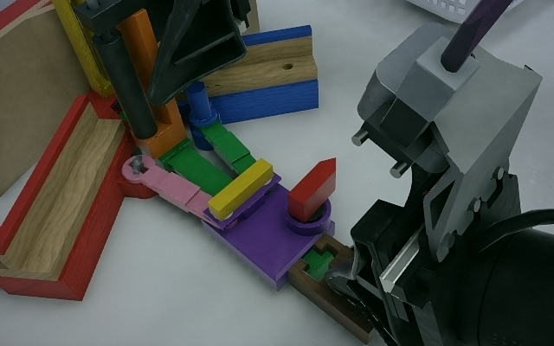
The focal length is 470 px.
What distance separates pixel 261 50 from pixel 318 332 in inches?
9.39

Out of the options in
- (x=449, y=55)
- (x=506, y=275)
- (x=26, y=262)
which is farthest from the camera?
(x=26, y=262)

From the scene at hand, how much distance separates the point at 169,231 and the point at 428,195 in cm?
24.9

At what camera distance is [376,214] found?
19.0cm

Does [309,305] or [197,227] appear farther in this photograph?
[197,227]

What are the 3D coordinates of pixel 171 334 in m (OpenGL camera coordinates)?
(-0.070, -0.108, -0.313)

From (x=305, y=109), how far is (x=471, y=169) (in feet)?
0.98

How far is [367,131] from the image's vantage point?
0.16m

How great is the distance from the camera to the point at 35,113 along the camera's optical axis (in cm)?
40.8

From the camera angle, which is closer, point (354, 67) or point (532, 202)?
point (532, 202)

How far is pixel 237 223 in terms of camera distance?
1.117 ft

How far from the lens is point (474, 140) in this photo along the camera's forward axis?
0.15m

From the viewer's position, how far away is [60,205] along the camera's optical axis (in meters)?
0.33

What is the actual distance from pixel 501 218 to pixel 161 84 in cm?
23.4

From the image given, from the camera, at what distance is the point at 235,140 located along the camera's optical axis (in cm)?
38.1

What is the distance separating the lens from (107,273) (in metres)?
0.35

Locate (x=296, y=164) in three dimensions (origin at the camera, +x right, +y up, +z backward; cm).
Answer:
(1.7, 0.7, -39.8)
